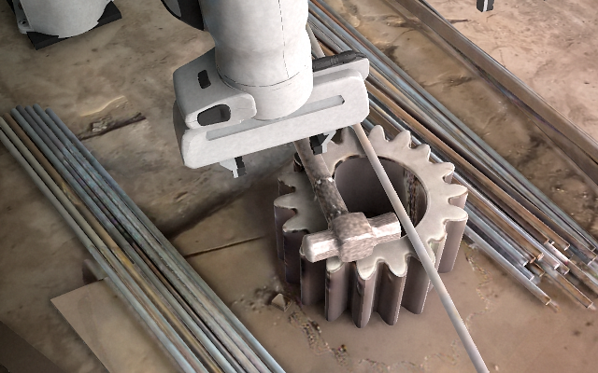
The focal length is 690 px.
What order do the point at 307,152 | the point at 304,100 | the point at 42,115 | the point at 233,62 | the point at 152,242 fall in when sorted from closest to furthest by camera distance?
the point at 233,62 < the point at 304,100 < the point at 307,152 < the point at 152,242 < the point at 42,115

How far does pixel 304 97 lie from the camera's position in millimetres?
641

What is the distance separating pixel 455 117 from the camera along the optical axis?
3.692ft

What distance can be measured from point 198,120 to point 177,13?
0.316 ft

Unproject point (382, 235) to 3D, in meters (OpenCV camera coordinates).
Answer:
(0.097, 0.057, 0.795)

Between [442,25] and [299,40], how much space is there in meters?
0.670

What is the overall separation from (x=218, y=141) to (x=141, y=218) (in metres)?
0.362

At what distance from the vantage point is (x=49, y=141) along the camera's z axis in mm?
1095

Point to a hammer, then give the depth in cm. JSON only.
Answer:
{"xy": [354, 244], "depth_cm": 78.1}

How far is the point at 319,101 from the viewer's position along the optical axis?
68.2 cm

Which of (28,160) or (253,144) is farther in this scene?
(28,160)

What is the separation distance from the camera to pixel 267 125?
0.684 meters

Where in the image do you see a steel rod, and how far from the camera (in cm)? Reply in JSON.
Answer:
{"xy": [501, 171], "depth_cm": 104.8}

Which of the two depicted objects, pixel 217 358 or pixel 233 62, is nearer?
pixel 233 62

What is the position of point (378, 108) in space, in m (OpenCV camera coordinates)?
(0.130, -0.127, 1.115)

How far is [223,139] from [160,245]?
339 mm

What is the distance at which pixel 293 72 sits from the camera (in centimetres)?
60.4

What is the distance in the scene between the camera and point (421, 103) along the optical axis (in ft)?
3.756

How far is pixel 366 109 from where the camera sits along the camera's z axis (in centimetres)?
71.1
